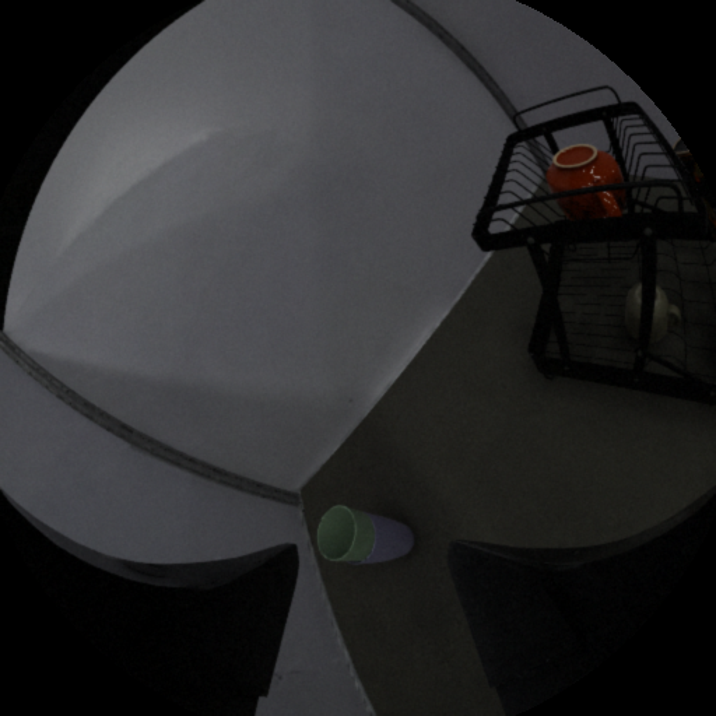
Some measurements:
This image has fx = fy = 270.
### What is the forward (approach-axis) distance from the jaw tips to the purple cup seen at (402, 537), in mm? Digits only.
195

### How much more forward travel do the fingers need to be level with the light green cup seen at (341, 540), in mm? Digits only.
201

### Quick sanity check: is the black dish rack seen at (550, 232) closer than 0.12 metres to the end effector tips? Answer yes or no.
no

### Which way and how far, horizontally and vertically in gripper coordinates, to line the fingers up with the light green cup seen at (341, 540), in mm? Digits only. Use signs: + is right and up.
[-30, -251]

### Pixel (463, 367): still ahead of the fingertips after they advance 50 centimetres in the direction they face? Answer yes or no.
no

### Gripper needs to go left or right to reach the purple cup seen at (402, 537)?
right

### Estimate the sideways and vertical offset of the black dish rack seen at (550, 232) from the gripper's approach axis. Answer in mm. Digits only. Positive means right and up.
[136, 142]

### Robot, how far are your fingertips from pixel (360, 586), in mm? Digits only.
442

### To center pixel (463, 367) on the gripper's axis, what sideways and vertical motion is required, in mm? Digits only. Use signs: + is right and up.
[187, -34]

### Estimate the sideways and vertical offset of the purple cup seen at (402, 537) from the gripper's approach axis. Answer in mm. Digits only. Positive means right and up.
[57, -240]

